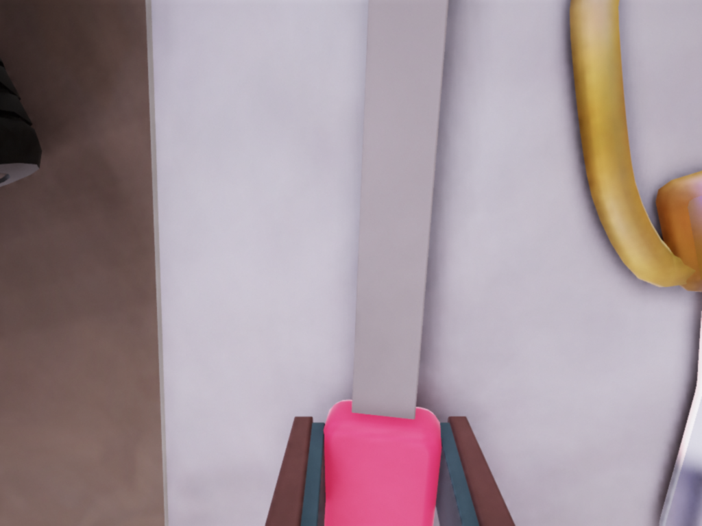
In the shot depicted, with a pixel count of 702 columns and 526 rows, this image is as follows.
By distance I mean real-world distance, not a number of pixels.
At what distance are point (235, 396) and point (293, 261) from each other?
49mm

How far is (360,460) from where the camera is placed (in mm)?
102

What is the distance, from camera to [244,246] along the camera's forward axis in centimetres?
12.2

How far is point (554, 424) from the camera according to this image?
12.6 cm

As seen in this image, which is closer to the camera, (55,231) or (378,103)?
(378,103)

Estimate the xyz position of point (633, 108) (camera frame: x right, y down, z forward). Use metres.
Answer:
(0.061, -0.034, 0.099)

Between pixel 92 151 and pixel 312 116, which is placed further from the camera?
pixel 92 151

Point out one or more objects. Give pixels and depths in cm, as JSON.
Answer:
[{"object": "scissors", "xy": [611, 191], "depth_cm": 9.6}]

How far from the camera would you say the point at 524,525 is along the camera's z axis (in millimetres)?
139

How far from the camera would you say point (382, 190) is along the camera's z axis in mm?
85

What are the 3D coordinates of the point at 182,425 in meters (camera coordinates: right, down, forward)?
(-0.054, 0.052, 0.145)

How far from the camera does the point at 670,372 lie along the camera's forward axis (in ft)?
0.383

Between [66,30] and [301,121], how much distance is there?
143 millimetres

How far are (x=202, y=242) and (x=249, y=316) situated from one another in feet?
0.080

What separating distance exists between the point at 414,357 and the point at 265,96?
0.070 m

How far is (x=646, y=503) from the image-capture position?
0.130 metres

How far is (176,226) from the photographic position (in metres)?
0.123

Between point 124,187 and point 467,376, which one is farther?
point 124,187
